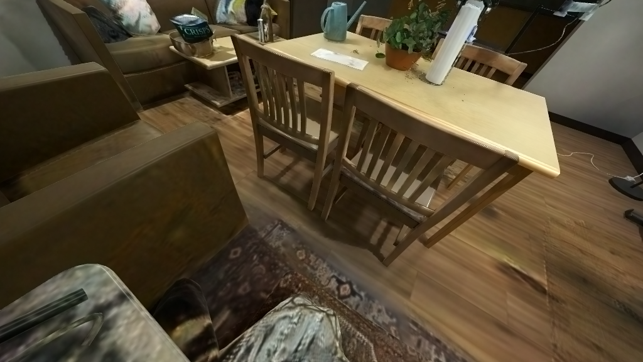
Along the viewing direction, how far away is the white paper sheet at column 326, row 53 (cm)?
105.0
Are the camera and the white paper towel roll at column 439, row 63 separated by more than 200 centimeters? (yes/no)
no
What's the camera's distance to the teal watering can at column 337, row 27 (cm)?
116.4
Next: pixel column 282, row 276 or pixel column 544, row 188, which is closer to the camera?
pixel column 282, row 276
